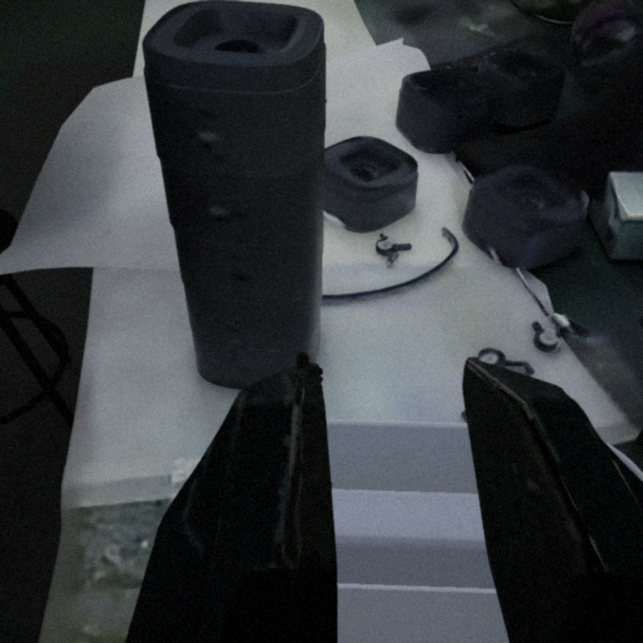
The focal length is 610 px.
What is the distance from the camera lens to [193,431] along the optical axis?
37.5cm

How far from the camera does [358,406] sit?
38.9 cm

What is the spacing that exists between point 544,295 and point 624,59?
0.418 metres

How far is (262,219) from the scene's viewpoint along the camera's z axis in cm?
30.1

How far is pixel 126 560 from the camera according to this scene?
12.51 inches

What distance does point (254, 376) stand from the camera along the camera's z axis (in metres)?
0.386

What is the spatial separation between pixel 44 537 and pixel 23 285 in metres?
0.729

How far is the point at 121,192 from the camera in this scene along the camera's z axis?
55.6 centimetres

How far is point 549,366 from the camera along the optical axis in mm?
415

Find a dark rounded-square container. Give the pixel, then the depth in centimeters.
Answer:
(207, 56), 25.5 centimeters

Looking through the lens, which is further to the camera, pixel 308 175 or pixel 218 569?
pixel 308 175

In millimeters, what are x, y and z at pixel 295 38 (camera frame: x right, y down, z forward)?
(-11, -125, 271)

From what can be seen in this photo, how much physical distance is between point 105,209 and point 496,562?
51.7 centimetres

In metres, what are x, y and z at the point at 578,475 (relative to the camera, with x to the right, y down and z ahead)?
(0.027, 0.016, 0.063)

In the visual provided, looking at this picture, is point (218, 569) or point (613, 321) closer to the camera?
point (218, 569)

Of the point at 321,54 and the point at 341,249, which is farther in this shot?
the point at 341,249

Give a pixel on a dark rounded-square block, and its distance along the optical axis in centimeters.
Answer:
(438, 122), 58.5 centimeters

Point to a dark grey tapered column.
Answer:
(275,328)

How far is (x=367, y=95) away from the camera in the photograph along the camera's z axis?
69.7 centimetres

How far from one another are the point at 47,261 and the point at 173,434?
20.9 centimetres
